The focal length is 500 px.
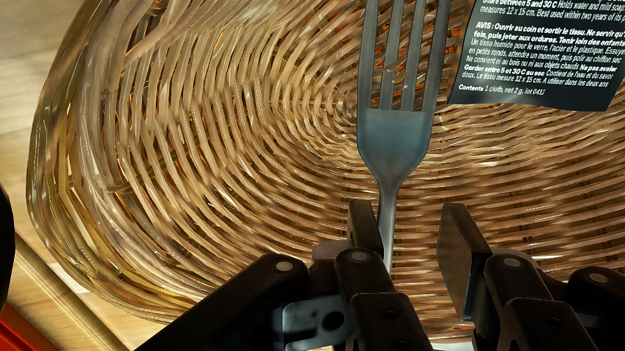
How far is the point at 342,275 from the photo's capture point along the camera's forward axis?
0.116 meters

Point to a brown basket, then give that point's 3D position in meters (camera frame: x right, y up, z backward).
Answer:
(209, 22), at (-0.025, 0.038, -0.124)

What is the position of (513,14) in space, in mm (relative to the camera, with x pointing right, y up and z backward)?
(50, 40, -124)

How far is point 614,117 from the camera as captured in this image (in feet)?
0.539

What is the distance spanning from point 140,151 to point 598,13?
0.417 feet

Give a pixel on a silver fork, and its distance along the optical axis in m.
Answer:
(403, 139), 0.162 m

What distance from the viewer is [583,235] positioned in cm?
17.3

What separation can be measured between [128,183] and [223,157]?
34 mm

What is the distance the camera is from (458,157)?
0.600 feet

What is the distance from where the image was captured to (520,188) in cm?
18.3

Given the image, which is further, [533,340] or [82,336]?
[82,336]

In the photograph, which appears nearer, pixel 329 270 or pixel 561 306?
pixel 561 306

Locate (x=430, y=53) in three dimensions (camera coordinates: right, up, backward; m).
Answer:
(0.035, 0.036, -0.147)

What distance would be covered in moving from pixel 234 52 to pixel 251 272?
69 millimetres

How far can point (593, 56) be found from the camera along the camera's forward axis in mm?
130

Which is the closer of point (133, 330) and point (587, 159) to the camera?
point (587, 159)

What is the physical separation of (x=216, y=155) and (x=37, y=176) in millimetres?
65

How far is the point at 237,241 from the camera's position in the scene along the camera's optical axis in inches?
7.05

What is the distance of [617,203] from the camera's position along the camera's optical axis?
0.168 m
